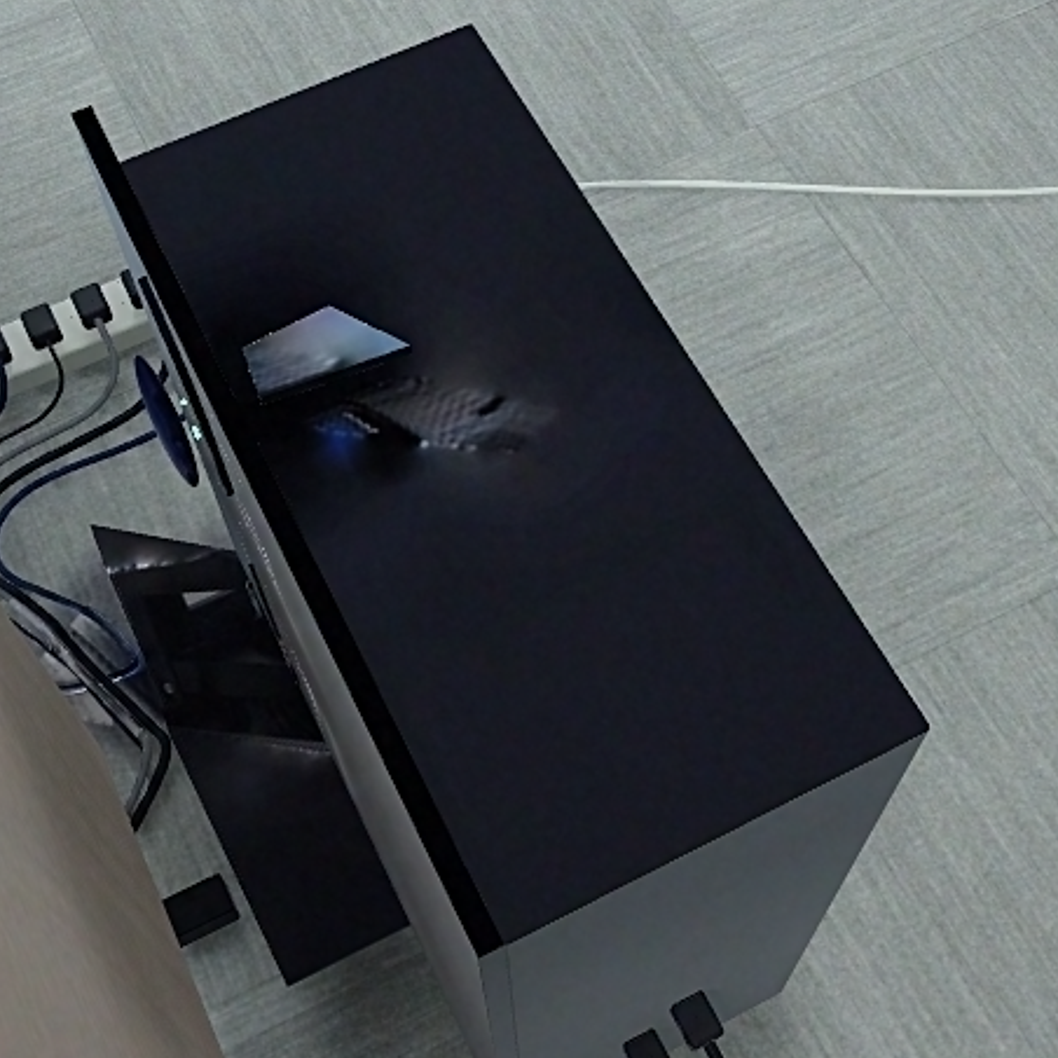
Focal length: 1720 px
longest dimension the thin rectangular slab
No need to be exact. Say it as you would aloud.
Six centimetres.
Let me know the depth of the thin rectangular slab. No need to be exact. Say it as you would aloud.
Eighty centimetres.
